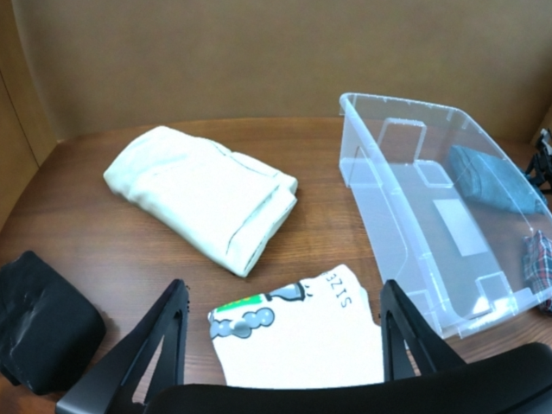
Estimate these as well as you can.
The camera sees the clear plastic container at (471,238) at a depth of 37.0 centimeters.
As far as I can tell, the folded black cloth at (55,319) is 21.5 centimeters from the camera.
The image puts the folded cream trousers at (205,195) at a depth of 37.7 centimeters.
The actual distance between the folded cream trousers at (205,195) and the clear plastic container at (471,238) is close to 43.8 centimeters.
The point at (508,16) lies at roughly 36.4 centimeters from the camera.
